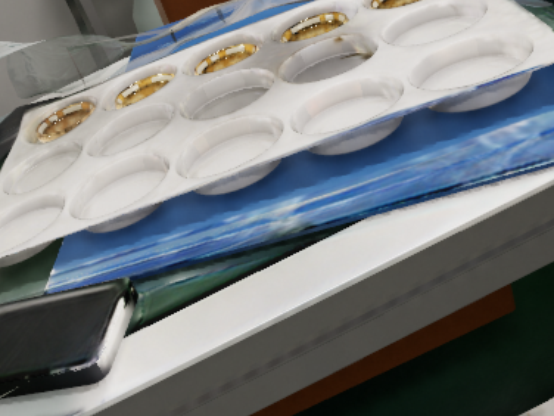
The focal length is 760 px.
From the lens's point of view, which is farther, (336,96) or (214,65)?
(214,65)

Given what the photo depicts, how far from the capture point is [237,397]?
43.5 centimetres

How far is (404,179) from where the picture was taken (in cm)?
48.2

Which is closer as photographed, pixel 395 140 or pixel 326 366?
pixel 326 366

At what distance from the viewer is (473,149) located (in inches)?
19.08

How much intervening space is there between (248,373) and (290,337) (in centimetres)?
3.3

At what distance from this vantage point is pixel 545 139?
46.9 cm

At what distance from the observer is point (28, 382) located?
0.421 metres

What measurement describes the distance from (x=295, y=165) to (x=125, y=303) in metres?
0.161

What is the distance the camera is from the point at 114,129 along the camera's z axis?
692mm

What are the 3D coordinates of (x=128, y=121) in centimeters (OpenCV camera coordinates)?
(-13.7, -7.9, 69.6)

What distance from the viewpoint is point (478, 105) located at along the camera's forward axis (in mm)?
518

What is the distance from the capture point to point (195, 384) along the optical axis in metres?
0.421

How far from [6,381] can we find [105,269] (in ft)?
0.359

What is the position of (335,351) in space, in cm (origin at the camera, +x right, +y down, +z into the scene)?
(3.3, 8.3, 44.6)

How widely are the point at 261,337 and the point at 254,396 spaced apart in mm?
40
